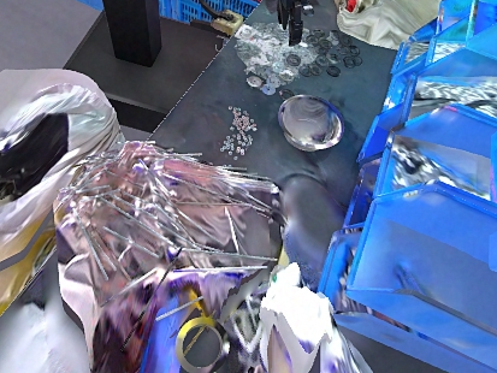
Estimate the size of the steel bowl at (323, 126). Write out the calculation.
Physical size: about 18.4 cm
Edge pixels: (279, 123), (344, 123)
Size in the image = 344 - 279 = 65 px
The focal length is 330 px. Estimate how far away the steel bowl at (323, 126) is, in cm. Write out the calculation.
Depth = focal length * physical size / size in the image = 330 * 18.4 / 65 = 93.4 cm
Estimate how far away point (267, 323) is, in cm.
68.9
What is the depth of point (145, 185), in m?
0.78
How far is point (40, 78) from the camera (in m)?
1.15
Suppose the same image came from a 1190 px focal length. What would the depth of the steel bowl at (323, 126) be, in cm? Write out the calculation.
Depth = focal length * physical size / size in the image = 1190 * 18.4 / 65 = 336.9 cm
